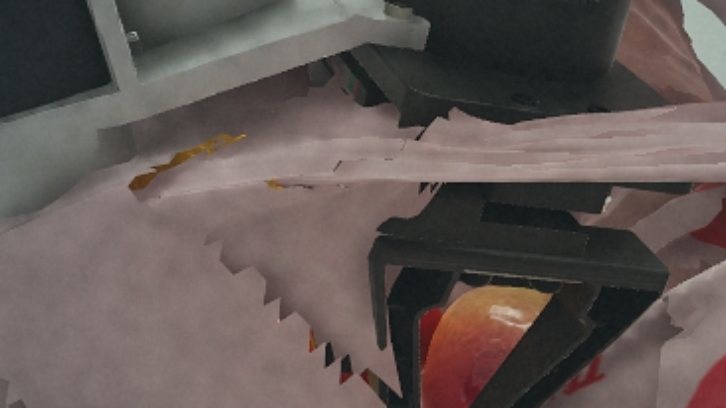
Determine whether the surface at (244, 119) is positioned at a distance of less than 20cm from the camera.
No.

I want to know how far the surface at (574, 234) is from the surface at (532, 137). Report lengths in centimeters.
Approx. 5.0cm.

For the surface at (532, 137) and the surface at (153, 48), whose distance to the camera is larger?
The surface at (153, 48).

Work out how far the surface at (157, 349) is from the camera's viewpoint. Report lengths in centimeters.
Approx. 29.7cm.

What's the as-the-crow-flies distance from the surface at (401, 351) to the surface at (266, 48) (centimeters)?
Approx. 6.7cm.

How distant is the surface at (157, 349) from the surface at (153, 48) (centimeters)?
Approx. 6.0cm.

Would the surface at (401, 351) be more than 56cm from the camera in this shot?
No.

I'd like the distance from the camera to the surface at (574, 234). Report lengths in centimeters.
Approx. 29.0cm.

